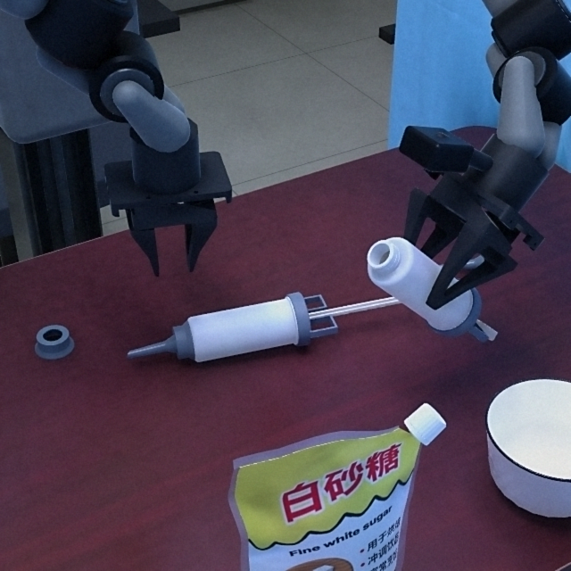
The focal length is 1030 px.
Which is nearest the camera out of the gray ring coupler at <49, 348> and the spot at <187, 135>?
The spot at <187, 135> is nearer the lens.
Say whether the white syringe barrel at <403, 270> is located less than 60 cm from the camera that shot this. Answer yes or no.
No
I'd like the distance from the camera to the spot at <112, 353>. Use cm.
Around 99.9 cm.
